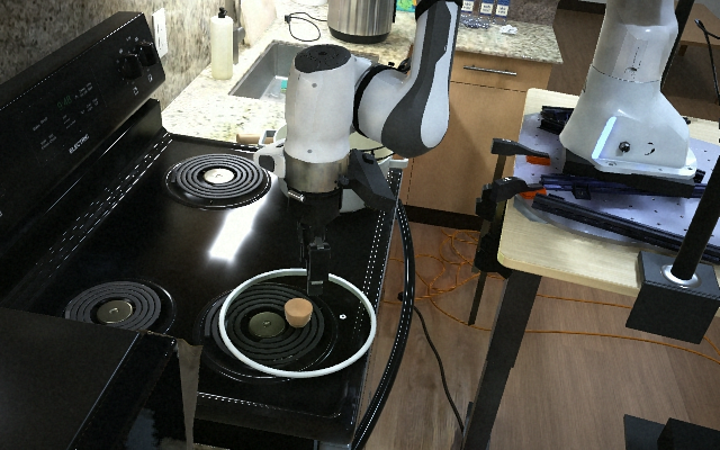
Operator: Find the distance between the surface at x=621, y=30 and the camera.
Robot: Around 3.2 feet
Operator: Under 7 feet from the camera, the surface at x=567, y=204?
Robot: Yes
Operator: how far away is the glass lid seen at x=276, y=307 from the camera in this shot
Robot: Around 3.5 feet
Operator: Give me the depth of the soap bottle seen at x=223, y=66.
Robot: Around 6.5 feet
Operator: I need the actual distance from the surface at x=671, y=57 to the surface at x=68, y=59, not the on-screen one.
Robot: Around 3.8 feet
Operator: How far off is the surface at x=68, y=59 from whoever took this picture?
Robot: Around 3.8 feet
